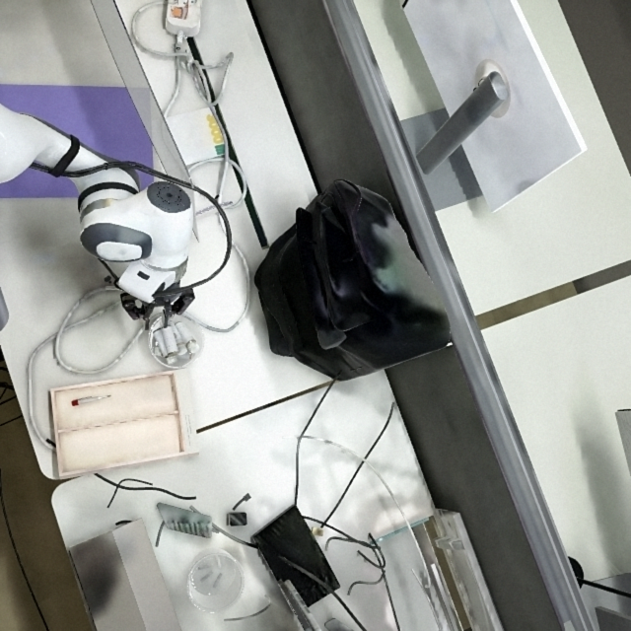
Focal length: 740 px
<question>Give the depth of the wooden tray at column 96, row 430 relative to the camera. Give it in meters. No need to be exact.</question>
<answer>1.5</answer>
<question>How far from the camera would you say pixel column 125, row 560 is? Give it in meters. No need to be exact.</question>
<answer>1.5</answer>
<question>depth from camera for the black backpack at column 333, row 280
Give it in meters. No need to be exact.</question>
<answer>1.3</answer>
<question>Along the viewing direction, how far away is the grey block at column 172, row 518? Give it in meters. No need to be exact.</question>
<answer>1.5</answer>
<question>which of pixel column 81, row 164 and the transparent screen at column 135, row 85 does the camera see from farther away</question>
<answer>transparent screen at column 135, row 85</answer>
